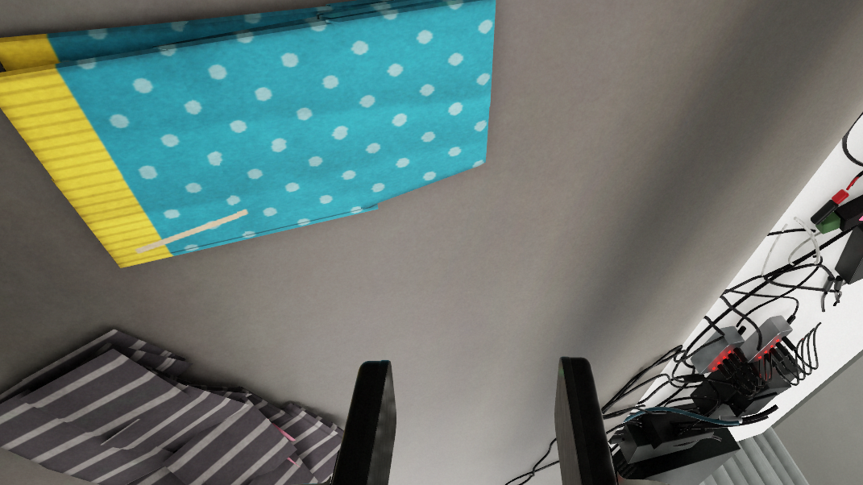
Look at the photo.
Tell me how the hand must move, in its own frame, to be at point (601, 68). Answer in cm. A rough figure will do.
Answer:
Right 9 cm, then down 3 cm, then forward 31 cm.
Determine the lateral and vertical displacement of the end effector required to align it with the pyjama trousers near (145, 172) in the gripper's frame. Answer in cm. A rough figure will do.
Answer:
Left 19 cm, then down 5 cm.
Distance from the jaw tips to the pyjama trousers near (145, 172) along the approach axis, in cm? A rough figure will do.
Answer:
20 cm.
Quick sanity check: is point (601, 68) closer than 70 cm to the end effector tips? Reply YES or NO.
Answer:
YES.
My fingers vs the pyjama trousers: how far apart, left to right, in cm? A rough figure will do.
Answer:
Left 19 cm.
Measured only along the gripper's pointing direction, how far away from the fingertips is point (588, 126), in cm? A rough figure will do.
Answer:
32 cm.
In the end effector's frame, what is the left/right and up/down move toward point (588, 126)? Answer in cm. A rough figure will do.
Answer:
Right 8 cm, then down 8 cm.
